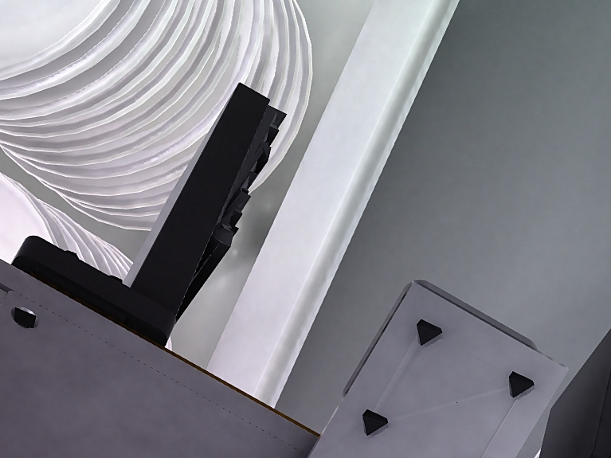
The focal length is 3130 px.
When you look at this picture and think about how far things are from the camera, which would you say is nearer, pixel (532, 193) or pixel (559, 455)?
Options: pixel (532, 193) | pixel (559, 455)
pixel (559, 455)
When you look at this picture and think about how far things are from the camera, which would you say is nearer, pixel (3, 72) or pixel (318, 361)?
Options: pixel (318, 361) | pixel (3, 72)
pixel (3, 72)
When you look at this picture and think about how far things are from the camera, which would you say is nearer, pixel (235, 282) or pixel (608, 345)?
Options: pixel (235, 282) | pixel (608, 345)
pixel (608, 345)
Measure the straight-line distance from pixel (235, 282) to pixel (3, 72).
Options: 13 in | 6 in | 9 in | 18 in
6 in
Quick check: how far is pixel (318, 361) from pixel (559, 455)?
Options: 9 in | 5 in
9 in
